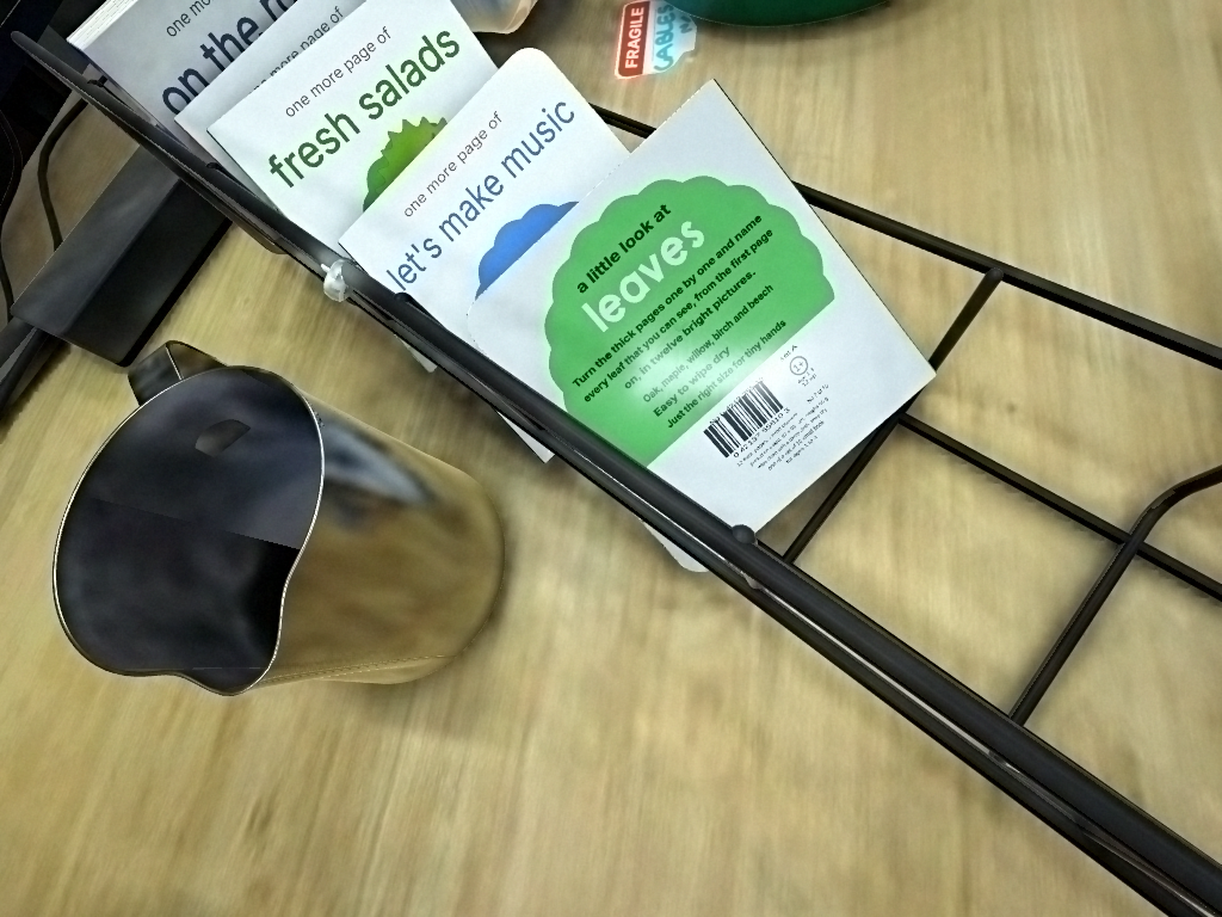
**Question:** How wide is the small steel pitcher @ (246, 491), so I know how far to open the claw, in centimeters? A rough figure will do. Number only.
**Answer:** 6

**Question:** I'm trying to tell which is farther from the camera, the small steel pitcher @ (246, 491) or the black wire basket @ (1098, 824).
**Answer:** small steel pitcher

